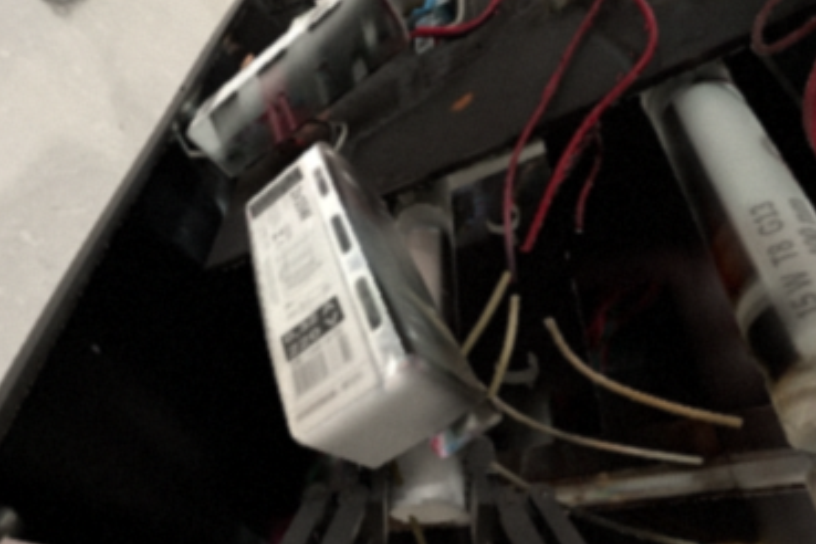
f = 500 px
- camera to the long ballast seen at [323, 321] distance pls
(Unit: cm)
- 12.6 centimeters.
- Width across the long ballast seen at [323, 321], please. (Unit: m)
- 0.050 meters.
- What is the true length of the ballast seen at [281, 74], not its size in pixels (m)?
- 0.109 meters.
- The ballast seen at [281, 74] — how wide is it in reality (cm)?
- 4.0 centimeters.
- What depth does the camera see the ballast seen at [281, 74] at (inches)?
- 8.7 inches.
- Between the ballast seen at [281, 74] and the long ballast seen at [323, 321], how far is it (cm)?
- 14.6 centimeters.
